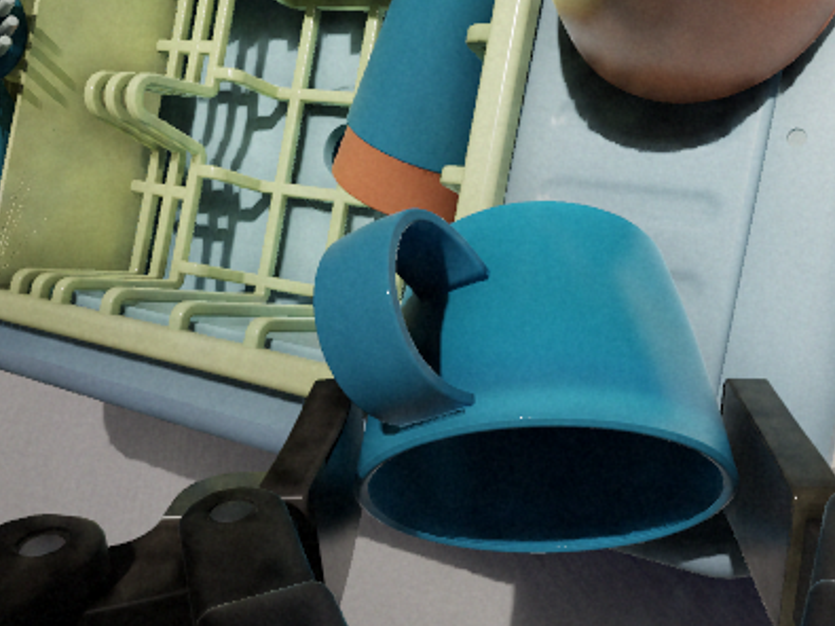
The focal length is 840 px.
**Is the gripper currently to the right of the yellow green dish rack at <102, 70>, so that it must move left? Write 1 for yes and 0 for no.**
1

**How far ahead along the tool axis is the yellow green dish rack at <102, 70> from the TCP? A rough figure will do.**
14 cm.

